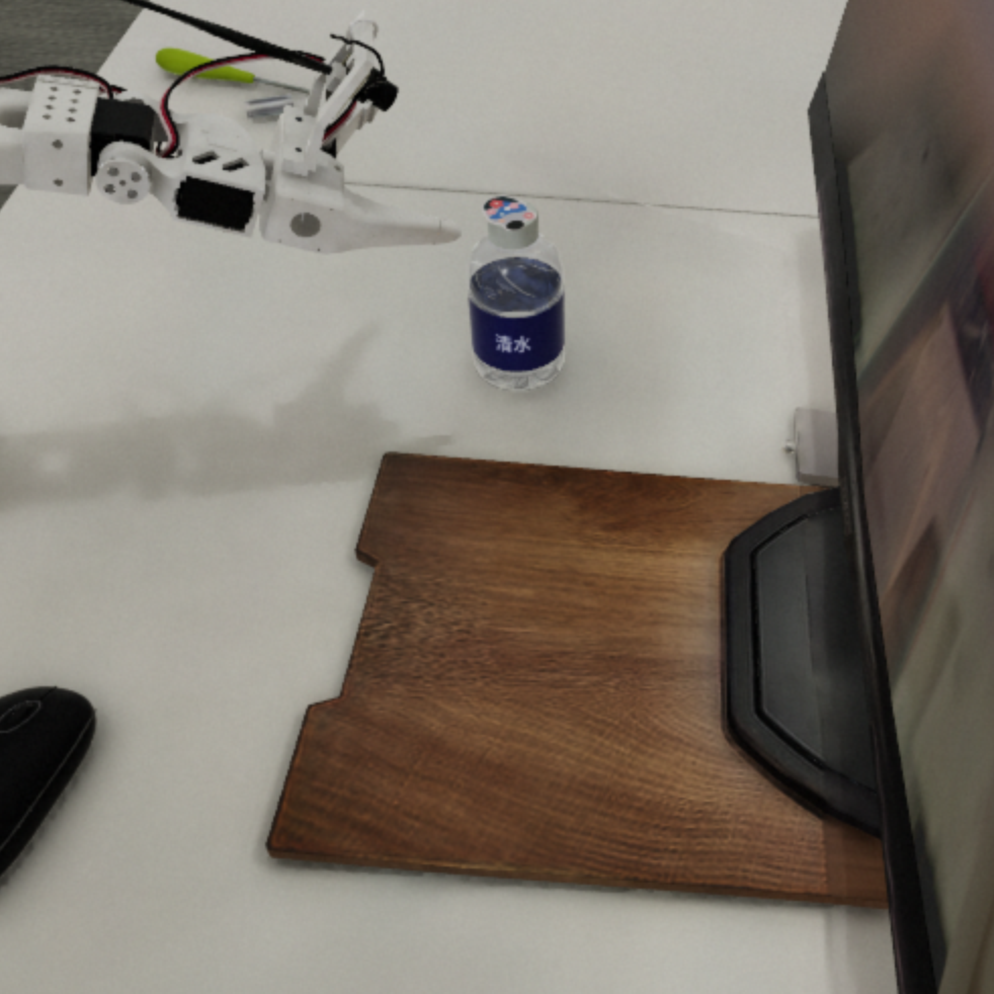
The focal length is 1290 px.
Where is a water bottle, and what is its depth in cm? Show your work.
Position in the image: (531, 333)
Opposite edges: (469, 315), (564, 311)
Apparent span = sqrt((564 - 469)^2 + (315 - 311)^2) = 95 px
Actual span ≈ 5.7 cm
Distance = focal length * actual span / apparent span = 1290 * 5.7 / 95 = 77.4 cm
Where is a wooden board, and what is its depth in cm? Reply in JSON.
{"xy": [573, 616], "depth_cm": 68.3}
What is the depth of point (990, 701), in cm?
41.9
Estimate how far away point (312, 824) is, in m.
0.598
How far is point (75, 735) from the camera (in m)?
0.619
